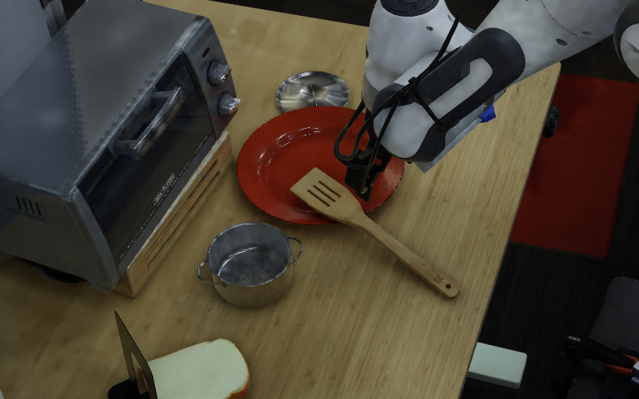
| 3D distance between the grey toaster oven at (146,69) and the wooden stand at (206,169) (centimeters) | 20 |
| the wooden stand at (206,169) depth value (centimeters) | 200 |
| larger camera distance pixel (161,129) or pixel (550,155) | pixel (550,155) |
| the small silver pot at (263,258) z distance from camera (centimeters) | 195 |
